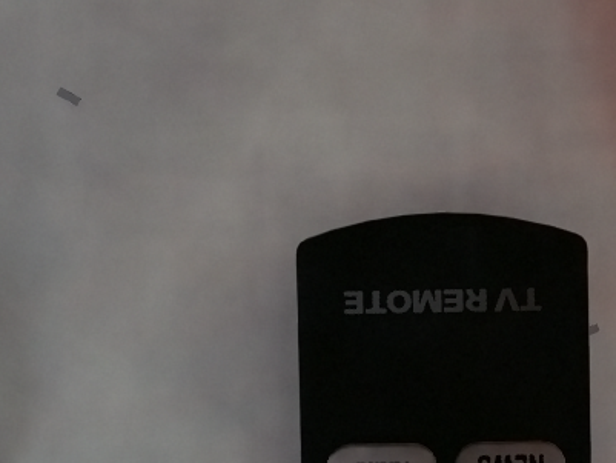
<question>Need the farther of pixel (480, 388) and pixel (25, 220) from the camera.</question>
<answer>Farther: pixel (25, 220)</answer>
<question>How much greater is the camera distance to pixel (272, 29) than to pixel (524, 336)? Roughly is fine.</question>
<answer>Around 6 centimeters deeper.</answer>
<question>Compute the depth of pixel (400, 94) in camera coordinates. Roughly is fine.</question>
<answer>Close to 19 centimeters.</answer>
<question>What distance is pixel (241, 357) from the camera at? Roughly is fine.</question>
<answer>19 centimeters, roughly.</answer>
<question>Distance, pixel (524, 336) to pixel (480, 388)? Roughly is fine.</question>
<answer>About 1 centimeter, straight-line.</answer>
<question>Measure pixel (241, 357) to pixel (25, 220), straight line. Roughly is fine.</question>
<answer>I'd say 5 centimeters.</answer>
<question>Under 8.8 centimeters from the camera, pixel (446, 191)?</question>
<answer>no</answer>
